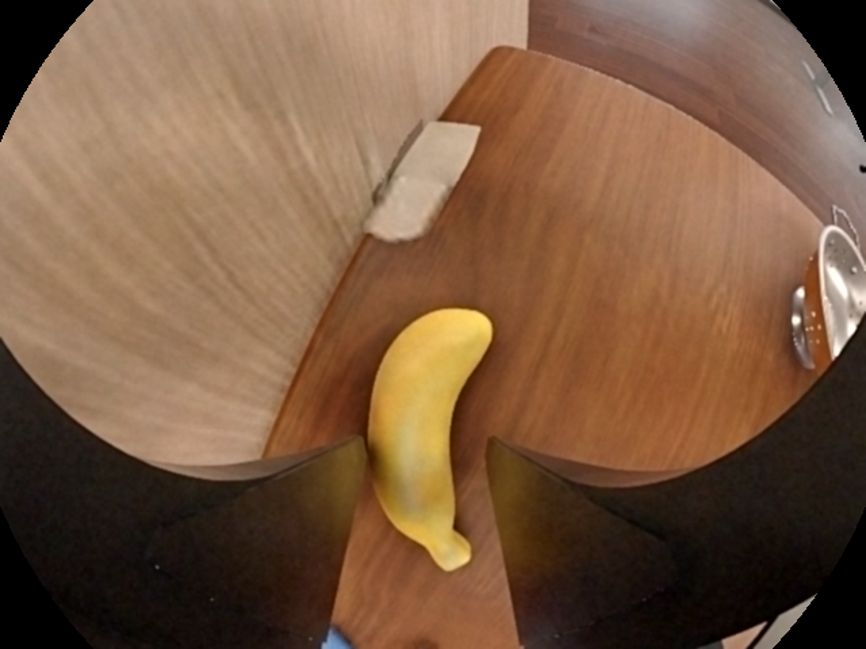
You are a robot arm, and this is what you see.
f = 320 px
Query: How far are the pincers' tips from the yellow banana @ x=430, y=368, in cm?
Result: The Euclidean distance from the gripper fingertips to the yellow banana is 3.1 cm.
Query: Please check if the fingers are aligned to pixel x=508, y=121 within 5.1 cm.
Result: No.
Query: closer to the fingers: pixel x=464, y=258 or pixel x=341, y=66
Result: If you compare pixel x=464, y=258 and pixel x=341, y=66, the one nearest the gripper jaws is pixel x=464, y=258.
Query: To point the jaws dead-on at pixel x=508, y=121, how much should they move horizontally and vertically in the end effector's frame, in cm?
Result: To center pixel x=508, y=121 on the tool axis, the gripper moves 4.1 cm to the right and 11.1 cm up.
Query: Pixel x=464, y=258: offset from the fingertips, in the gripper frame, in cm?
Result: Using the gripper's own axes, the move from the fingertips to pixel x=464, y=258 is 1.6 cm to the right, 4.8 cm up and 5.7 cm forward.
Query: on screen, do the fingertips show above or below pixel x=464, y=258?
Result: In the picture, the fingertips are below pixel x=464, y=258.
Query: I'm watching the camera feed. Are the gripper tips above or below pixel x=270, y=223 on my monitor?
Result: The gripper tips appear below pixel x=270, y=223 in the image.
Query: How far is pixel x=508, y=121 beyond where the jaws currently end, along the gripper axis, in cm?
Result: The forward distance from the fingertips along the approach axis to pixel x=508, y=121 is 10.2 cm.
